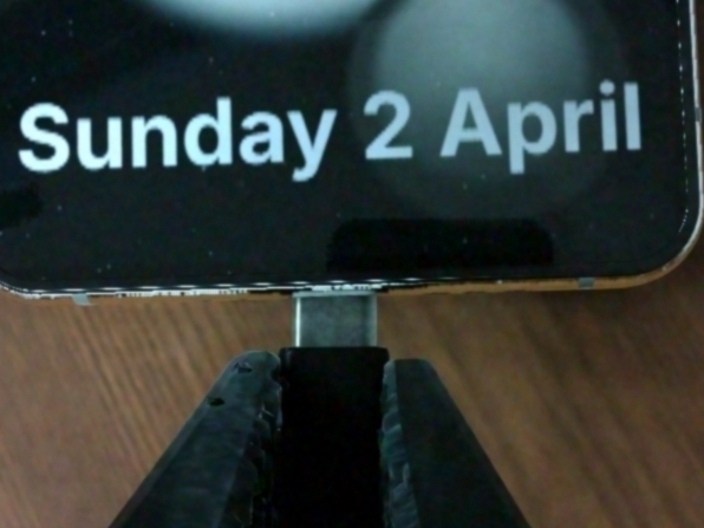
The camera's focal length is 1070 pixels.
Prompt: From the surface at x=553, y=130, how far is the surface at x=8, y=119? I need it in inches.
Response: 2 inches

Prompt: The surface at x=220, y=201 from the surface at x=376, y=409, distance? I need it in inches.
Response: 1 inch

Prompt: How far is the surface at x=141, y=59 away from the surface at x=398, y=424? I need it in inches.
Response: 2 inches

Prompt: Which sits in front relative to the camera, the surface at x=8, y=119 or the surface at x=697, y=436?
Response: The surface at x=8, y=119

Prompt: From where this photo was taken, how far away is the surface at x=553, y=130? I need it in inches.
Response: 4 inches

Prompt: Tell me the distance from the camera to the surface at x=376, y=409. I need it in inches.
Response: 4 inches

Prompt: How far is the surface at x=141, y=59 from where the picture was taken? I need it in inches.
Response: 4 inches

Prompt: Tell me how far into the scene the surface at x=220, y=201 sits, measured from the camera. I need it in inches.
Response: 4 inches

